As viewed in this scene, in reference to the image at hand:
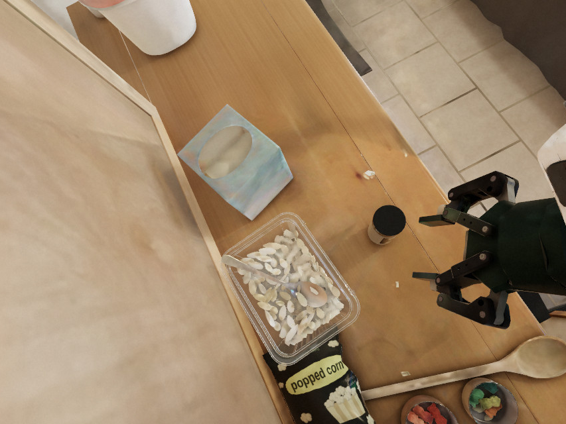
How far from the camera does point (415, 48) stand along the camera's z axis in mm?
1588

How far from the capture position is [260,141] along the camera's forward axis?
46.4 cm

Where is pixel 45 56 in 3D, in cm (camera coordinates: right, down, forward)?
(-27.4, -18.0, 37.8)

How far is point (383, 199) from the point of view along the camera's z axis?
54.4 centimetres

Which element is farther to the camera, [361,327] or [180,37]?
[180,37]

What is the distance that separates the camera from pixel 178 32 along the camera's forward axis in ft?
2.15

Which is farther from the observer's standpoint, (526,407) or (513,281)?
(526,407)

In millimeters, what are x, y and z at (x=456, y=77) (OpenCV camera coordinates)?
(821, -635, 1517)

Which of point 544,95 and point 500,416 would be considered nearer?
point 500,416

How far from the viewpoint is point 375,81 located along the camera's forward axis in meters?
1.57

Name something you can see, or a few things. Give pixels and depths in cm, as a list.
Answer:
- blue tissue box (249, 184): 46.3 cm
- wooden spoon (538, 363): 44.5 cm
- small measuring cup (507, 402): 44.2 cm

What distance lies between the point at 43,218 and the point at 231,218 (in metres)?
0.34

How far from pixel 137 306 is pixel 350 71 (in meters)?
0.54

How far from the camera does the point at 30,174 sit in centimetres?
26.4

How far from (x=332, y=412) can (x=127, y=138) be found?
47.4 centimetres

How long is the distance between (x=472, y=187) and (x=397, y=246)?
0.719 ft

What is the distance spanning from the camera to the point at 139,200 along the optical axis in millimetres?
405

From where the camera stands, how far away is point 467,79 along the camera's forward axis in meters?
1.51
